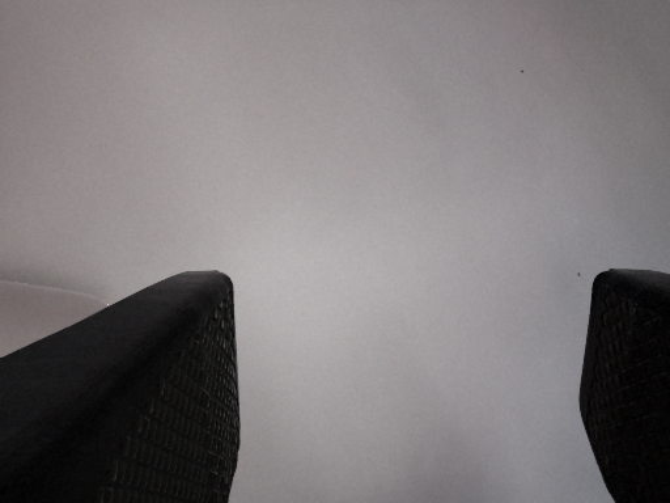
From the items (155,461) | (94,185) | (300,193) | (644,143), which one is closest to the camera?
(155,461)

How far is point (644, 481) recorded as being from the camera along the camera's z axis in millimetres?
62

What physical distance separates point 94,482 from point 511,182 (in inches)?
16.09

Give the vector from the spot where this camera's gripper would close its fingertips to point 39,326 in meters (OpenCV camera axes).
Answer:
(-0.123, 0.018, 0.157)

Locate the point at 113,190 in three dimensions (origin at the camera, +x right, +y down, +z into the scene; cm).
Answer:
(-10.2, -2.8, 28.0)

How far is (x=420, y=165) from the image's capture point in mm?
380

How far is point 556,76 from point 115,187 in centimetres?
36.3

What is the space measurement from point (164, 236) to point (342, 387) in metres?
0.114

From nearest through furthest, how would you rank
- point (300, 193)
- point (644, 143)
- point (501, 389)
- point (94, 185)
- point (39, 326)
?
point (39, 326)
point (94, 185)
point (300, 193)
point (501, 389)
point (644, 143)

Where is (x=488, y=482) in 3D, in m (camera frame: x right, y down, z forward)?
(0.083, 0.124, 0.326)

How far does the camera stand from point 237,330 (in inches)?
11.27

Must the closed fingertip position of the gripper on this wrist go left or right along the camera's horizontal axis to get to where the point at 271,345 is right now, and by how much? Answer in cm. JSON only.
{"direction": "left", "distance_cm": 4.1}

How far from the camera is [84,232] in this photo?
10.53 inches

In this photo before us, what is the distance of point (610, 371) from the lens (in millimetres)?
69

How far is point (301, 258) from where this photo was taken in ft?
1.037

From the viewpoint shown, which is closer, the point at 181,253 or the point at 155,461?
the point at 155,461

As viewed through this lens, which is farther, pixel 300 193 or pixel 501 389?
pixel 501 389

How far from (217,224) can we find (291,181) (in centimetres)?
5.1

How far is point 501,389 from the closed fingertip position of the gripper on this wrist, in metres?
0.297

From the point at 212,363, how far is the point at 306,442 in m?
0.237

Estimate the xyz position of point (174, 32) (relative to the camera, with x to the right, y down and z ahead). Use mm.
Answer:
(-86, -117, 325)

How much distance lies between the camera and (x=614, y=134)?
1.631 ft

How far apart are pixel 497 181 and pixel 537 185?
3.8 centimetres

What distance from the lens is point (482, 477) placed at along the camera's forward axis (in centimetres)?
32.5

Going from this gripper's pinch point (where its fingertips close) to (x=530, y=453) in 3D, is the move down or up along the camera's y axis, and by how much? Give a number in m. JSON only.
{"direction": "down", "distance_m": 0.104}

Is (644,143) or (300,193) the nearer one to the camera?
(300,193)

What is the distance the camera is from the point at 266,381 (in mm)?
285
